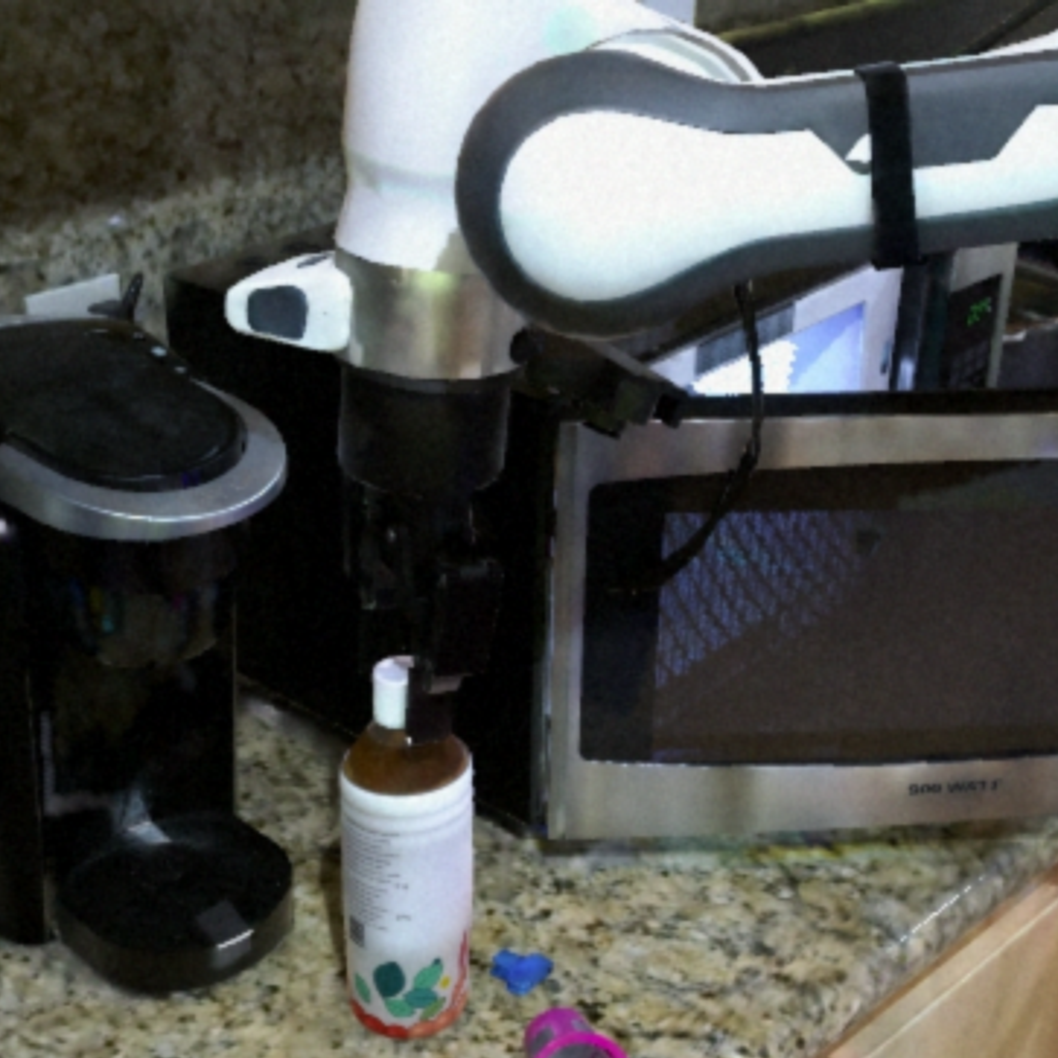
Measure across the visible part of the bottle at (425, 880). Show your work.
Real span ≈ 6.5 cm
Edge pixels: (341, 880), (471, 880)
Span in the image = 471 - 341 = 130 px
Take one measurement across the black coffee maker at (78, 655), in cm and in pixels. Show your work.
Real span ≈ 35.3 cm
Edge pixels: (36, 323), (120, 984)
Span in the image = √((120 - 36)² + (984 - 323)²) = 666 px
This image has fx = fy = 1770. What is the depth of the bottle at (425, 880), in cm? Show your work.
Distance = focal length · real span / span in the image = 1770 · 6.5 / 130 = 88.5 cm
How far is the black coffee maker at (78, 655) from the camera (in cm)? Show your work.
Distance = focal length · real span / span in the image = 1770 · 35.3 / 666 = 93.8 cm
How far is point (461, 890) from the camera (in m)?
0.885
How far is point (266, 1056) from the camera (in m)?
0.910
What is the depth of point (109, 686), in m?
0.983
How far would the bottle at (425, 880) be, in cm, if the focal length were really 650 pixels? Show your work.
Distance = focal length · real span / span in the image = 650 · 6.5 / 130 = 32.5 cm
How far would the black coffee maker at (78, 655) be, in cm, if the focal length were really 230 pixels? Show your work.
Distance = focal length · real span / span in the image = 230 · 35.3 / 666 = 12.2 cm
